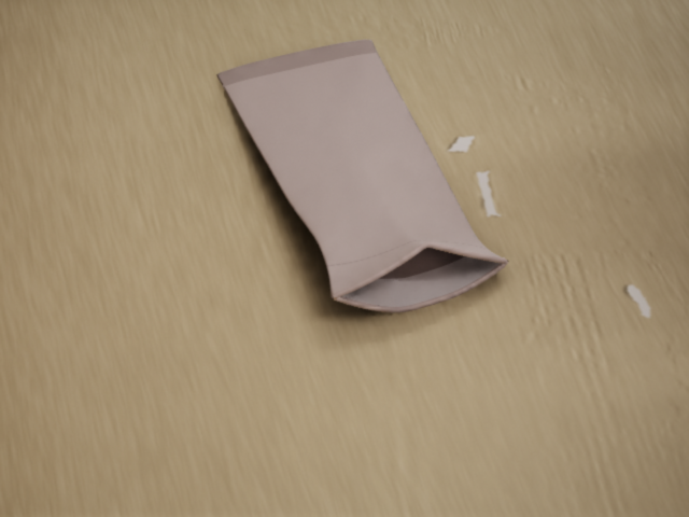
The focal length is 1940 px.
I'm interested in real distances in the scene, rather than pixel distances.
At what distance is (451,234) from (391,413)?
0.098 meters

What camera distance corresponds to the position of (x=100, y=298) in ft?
2.778

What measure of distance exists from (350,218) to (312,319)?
0.050 metres

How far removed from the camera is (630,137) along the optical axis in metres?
0.920

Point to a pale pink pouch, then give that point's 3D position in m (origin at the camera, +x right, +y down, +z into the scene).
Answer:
(335, 168), at (-0.004, -0.041, 0.885)

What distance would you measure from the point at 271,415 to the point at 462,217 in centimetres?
14.1

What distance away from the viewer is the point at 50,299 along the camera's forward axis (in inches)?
33.31

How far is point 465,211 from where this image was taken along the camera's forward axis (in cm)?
88.5

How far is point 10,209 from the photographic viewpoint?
884mm

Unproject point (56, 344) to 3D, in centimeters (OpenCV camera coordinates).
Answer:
(-12.3, 3.7, 82.9)

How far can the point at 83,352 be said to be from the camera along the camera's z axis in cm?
82.5

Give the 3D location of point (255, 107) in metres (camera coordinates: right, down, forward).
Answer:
(-0.042, -0.072, 0.925)

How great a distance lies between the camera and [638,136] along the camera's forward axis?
0.920 m

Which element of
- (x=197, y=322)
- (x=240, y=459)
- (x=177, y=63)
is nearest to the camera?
(x=240, y=459)

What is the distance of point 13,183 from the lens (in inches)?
35.26

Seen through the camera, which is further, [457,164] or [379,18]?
[379,18]

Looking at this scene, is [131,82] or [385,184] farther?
[131,82]

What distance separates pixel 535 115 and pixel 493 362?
0.517 feet
